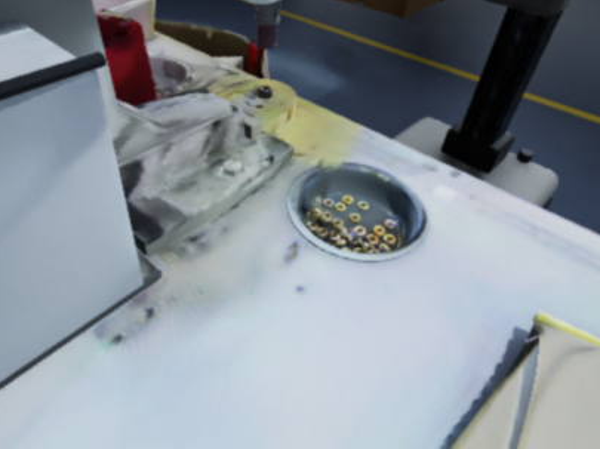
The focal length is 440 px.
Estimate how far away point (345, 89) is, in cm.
209.2
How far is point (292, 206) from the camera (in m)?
0.371
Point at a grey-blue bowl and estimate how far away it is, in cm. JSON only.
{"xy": [357, 178], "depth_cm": 41.6}
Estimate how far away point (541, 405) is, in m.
0.215
